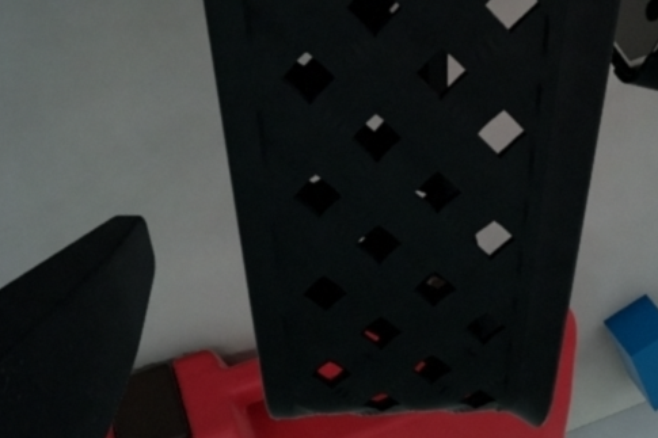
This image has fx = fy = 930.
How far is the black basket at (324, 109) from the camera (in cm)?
15.3
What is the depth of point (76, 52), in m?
0.373
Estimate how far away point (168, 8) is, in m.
0.378
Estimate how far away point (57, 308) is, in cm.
10.3
